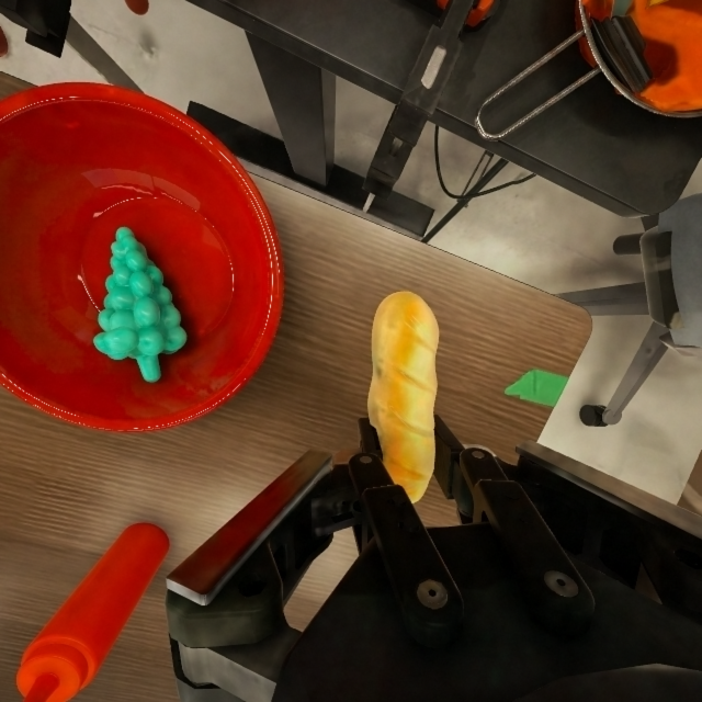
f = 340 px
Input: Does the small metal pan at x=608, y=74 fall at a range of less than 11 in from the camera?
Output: yes
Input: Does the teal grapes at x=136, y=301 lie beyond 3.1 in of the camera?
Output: yes
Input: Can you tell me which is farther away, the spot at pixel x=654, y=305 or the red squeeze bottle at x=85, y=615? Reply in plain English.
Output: Probably the spot at pixel x=654, y=305.
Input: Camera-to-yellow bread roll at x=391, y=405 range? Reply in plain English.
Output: That's 5.7 in.
